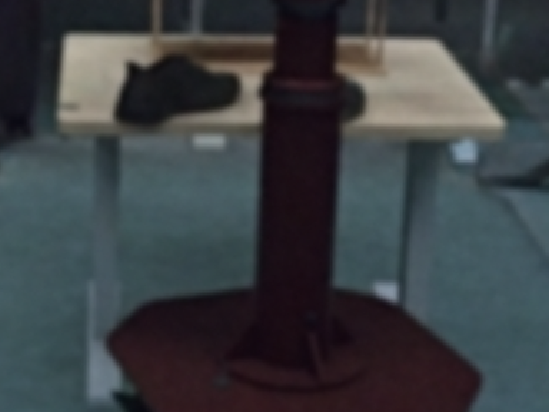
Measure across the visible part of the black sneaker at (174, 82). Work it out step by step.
Actual span ≈ 11.1 cm
Opposite edges: (170, 54), (179, 115)
Span in pixels = sqrt((179 - 170)^2 + (115 - 54)^2) = 62 px
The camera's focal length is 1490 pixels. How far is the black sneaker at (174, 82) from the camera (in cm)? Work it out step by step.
Distance = focal length * actual span / span in pixels = 1490 * 11.1 / 62 = 266.8 cm
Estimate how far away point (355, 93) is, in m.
2.670
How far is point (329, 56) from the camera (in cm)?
233.0
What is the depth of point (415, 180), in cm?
294.2
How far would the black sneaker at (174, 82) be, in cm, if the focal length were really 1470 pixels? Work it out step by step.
Distance = focal length * actual span / span in pixels = 1470 * 11.1 / 62 = 263.2 cm
